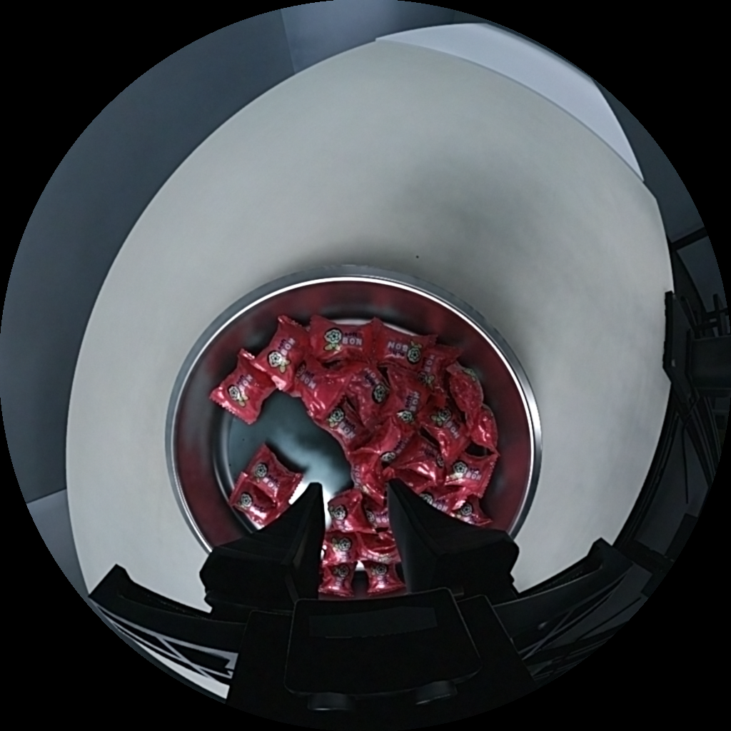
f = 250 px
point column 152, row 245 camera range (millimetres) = 165
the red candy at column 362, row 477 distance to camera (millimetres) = 134
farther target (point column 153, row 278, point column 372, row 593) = point column 153, row 278
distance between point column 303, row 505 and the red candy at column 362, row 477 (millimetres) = 57
